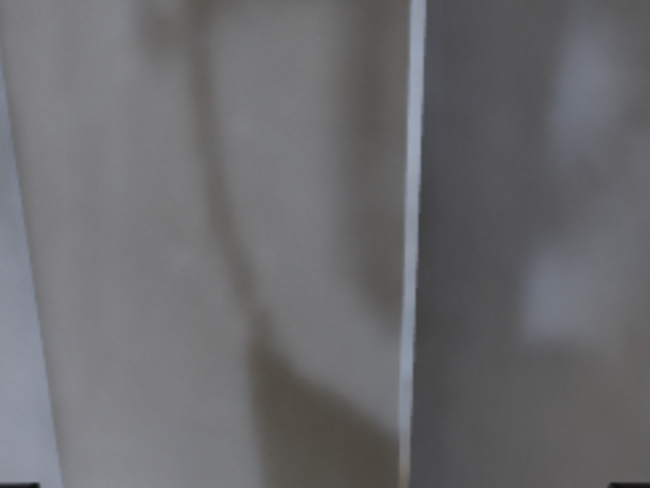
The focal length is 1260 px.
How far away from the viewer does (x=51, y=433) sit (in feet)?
1.022

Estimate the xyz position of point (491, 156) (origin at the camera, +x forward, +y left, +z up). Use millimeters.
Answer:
(188, -24, 13)

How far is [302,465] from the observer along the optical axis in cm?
18.5

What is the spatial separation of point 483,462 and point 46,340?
11.9 centimetres

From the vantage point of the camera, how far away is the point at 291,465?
18.9 cm

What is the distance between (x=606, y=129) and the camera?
17.1 centimetres

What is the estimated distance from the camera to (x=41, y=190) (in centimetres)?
25.6

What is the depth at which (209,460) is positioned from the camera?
0.222m

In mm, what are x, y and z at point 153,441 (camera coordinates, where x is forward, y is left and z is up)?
(247, 34, -39)

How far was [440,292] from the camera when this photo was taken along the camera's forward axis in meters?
0.207

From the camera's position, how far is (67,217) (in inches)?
9.69

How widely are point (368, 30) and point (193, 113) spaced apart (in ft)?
0.175

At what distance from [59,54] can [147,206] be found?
0.035 metres

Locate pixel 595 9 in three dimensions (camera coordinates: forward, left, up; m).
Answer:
(0.165, -0.034, 0.029)

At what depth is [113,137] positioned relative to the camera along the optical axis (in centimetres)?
20.9
